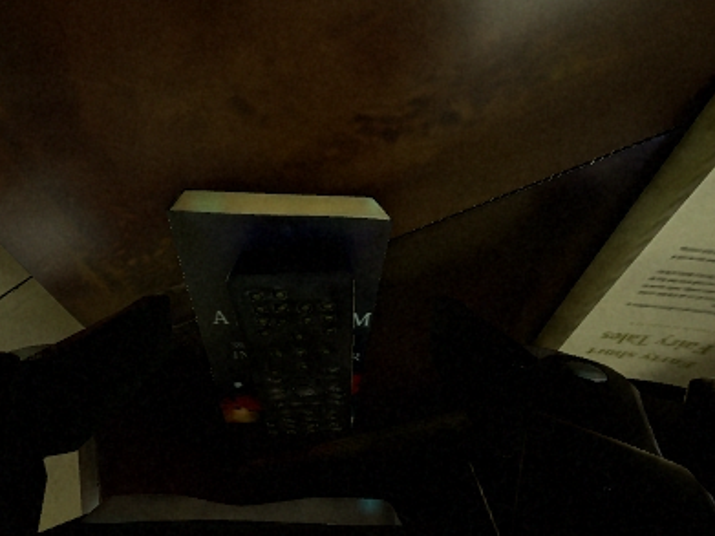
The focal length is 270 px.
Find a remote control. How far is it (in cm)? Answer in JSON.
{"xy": [289, 381], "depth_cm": 15.7}
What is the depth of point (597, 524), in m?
0.02
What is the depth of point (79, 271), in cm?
19.2
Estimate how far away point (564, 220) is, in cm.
16.6
